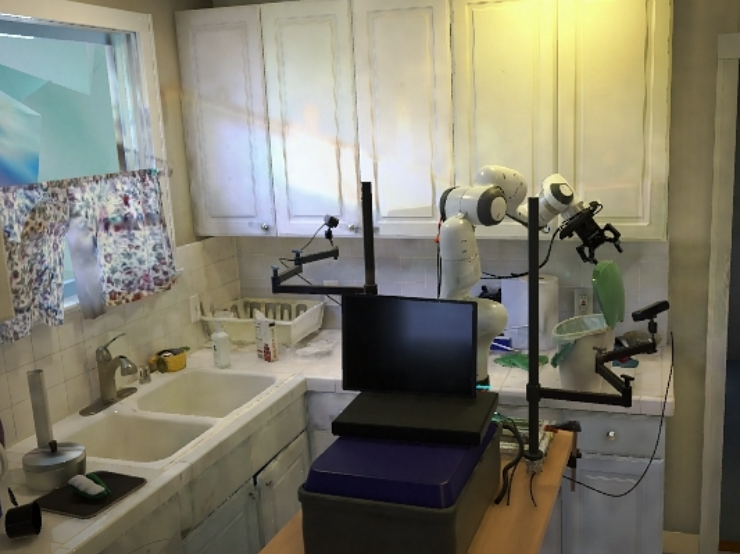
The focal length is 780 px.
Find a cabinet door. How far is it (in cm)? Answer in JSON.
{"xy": [211, 115], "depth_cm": 317.2}
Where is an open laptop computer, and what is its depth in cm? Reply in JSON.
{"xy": [407, 361], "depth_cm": 206.9}
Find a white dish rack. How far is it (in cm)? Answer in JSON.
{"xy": [308, 322], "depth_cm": 341.5}
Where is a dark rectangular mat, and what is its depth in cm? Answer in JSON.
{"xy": [63, 497], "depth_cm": 202.8}
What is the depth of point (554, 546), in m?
2.778
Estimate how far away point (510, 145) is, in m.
2.836
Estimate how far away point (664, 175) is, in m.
2.699
